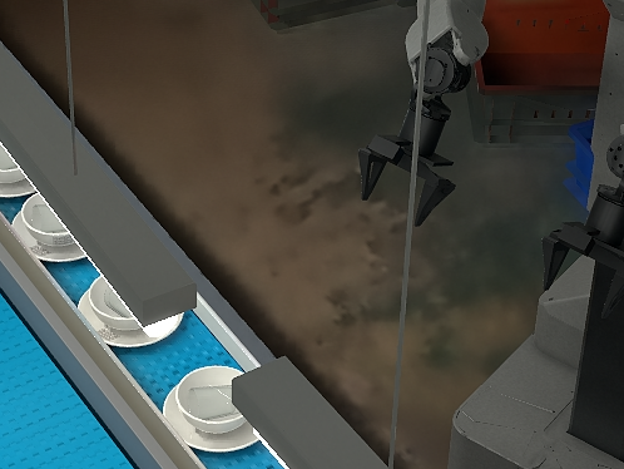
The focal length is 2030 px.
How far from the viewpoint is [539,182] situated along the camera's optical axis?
4665 mm

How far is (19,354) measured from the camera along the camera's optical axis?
296.5cm

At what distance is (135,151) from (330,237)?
0.536 m

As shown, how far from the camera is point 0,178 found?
321.0 centimetres

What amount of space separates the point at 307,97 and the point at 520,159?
1.784 feet

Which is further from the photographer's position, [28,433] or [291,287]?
[291,287]

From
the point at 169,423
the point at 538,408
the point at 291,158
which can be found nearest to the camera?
the point at 169,423

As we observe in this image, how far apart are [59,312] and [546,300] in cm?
120.8

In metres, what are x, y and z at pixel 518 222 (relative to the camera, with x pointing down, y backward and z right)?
(-0.027, -4.554, 0.461)

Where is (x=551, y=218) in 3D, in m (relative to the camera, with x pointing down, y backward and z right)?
(-0.035, -4.567, 0.538)

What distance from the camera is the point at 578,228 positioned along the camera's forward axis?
107.11 inches

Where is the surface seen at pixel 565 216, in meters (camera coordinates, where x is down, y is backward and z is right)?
(-0.041, -4.575, 0.570)

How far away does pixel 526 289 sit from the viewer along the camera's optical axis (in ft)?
14.386

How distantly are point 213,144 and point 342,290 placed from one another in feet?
1.894

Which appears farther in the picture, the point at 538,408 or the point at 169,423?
the point at 538,408

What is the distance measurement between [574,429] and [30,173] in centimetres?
228.7

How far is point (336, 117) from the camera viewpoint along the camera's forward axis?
4830 millimetres

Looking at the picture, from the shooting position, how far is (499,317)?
4.313 m

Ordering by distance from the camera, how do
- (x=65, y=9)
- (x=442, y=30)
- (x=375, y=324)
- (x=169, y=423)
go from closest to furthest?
(x=65, y=9)
(x=169, y=423)
(x=442, y=30)
(x=375, y=324)

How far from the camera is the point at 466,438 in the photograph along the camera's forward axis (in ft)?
12.196

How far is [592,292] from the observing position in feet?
11.518

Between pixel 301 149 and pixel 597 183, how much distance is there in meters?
1.479

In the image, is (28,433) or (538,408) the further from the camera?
(538,408)
